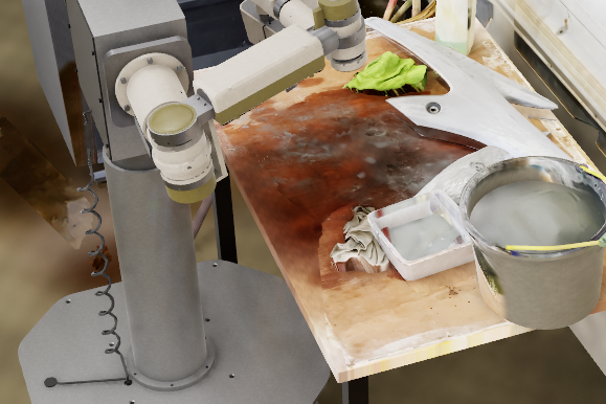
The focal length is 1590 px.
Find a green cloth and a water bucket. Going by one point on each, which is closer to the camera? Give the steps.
Green cloth: pixel (384, 79), depth: about 351.7 cm
Water bucket: pixel (556, 226), depth: about 293.3 cm
Depths: 293.3 < 351.7
Answer: water bucket
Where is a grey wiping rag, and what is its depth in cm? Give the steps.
Position in the image: (359, 254)
Edge pixels: (331, 250), (374, 237)
Apparent size = sqrt((374 - 331)^2 + (250 - 237)^2) = 45 px
Real size: about 9.0 cm
Depth = focal length * real size / apparent size = 1590 * 9.0 / 45 = 318.0 cm
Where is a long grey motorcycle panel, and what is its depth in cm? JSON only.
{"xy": [468, 117], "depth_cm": 337.3}
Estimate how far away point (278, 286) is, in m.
3.609
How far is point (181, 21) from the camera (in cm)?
275.8
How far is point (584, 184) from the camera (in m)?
2.990
